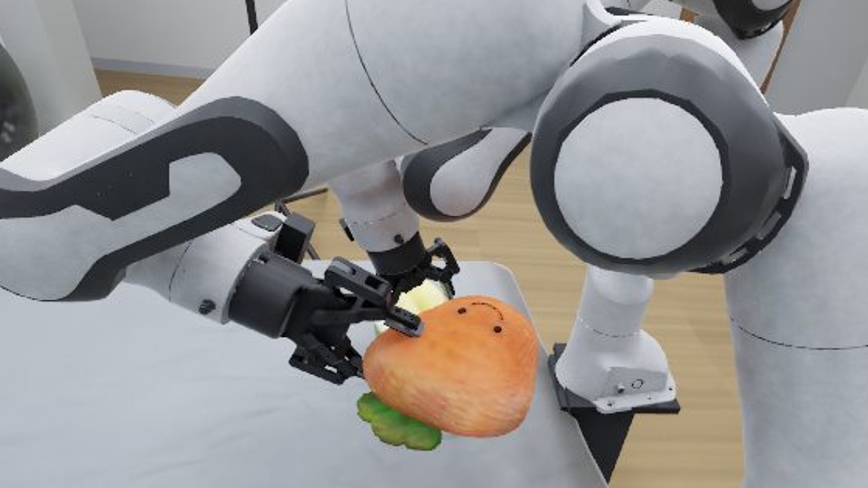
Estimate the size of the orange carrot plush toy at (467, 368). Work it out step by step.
Actual size: about 17.1 cm
Edge pixels: (371, 389), (538, 354)
Apparent size = sqrt((538 - 371)^2 + (389 - 354)^2) = 171 px
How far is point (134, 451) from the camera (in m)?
0.759
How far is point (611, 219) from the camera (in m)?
0.218
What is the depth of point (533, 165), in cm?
23.1
